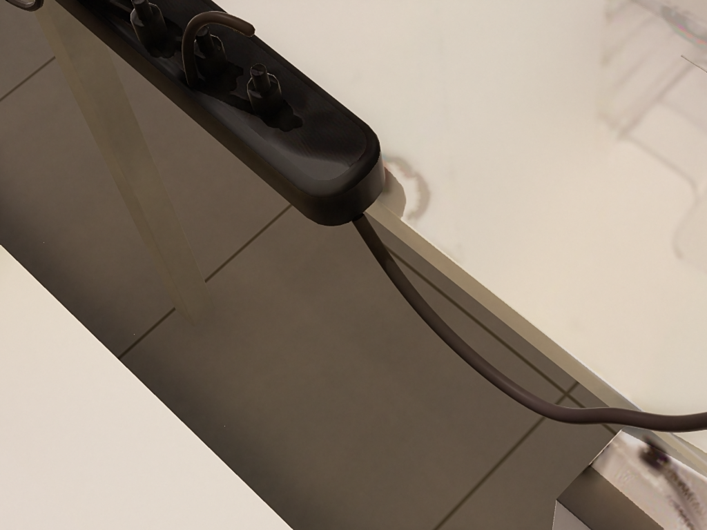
Input: Out of the dark cord seen at (392, 268) and point (74, 47), which is closer in? Reply in plain English.
Output: That would be the dark cord seen at (392, 268).
Input: How far would I have to move to get from the dark cord seen at (392, 268) to the black power strip seen at (228, 84) in a straight line? I need it in centimetres. Roughly is fine. Reply in plain English.
Output: Just about 14 cm.
Input: How far back from the lens is the black power strip seen at (228, 84)? I need it in centimetres. Roughly is fine. Reply in plain English.
Output: Roughly 73 cm from the viewpoint.
Input: how far apart point (239, 121) and point (77, 90)
I need it in centimetres. Roughly is fine. Reply in plain English.
Output: They're about 60 cm apart.
Input: Estimate the camera's range to point (77, 90). I need it in centimetres. Roughly is fine. Reply in plain English.
Output: Point (77, 90) sits about 127 cm away.
